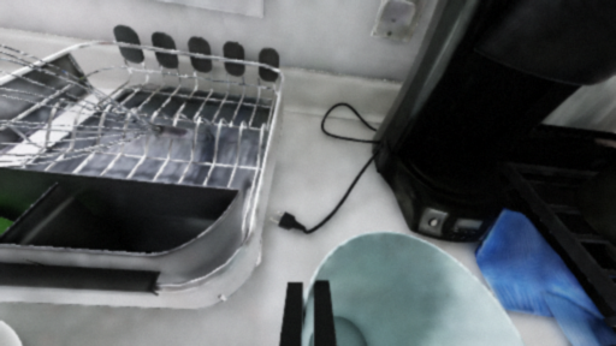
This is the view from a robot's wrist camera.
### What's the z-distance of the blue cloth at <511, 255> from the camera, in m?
From where the picture was taken, the blue cloth at <511, 255> is about 0.304 metres away.

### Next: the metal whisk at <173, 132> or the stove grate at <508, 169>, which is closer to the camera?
From the camera's viewpoint, the closer of the metal whisk at <173, 132> and the stove grate at <508, 169> is the metal whisk.

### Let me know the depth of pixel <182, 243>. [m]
The distance from the camera to pixel <182, 243> is 0.194 metres.

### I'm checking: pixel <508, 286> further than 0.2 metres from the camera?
yep

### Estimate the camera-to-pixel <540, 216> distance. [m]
The depth of pixel <540, 216> is 0.336 metres.

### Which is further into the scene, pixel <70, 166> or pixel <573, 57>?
Of the two, pixel <70, 166> and pixel <573, 57>, the farther is pixel <70, 166>.

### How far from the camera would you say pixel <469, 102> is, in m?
The distance between the lens and pixel <469, 102> is 0.356 metres.

